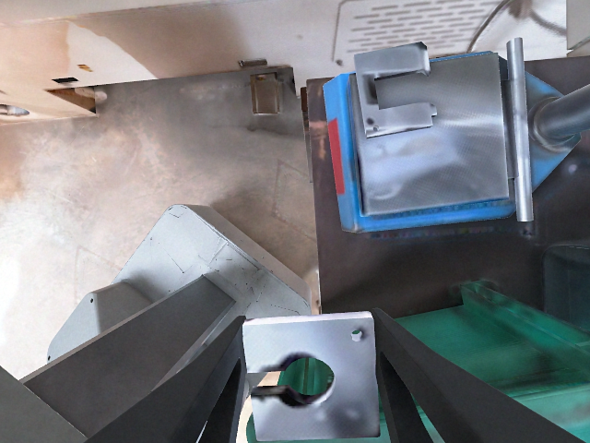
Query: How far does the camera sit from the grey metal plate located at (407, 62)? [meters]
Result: around 0.20 meters
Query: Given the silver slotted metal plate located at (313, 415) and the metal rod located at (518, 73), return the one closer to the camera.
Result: the silver slotted metal plate
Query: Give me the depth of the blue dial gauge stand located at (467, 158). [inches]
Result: around 8 inches
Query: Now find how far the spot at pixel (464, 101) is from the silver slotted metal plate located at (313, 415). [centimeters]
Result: around 22 centimeters
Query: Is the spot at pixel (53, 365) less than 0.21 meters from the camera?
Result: nope
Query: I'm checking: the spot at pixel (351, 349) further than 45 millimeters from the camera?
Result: yep
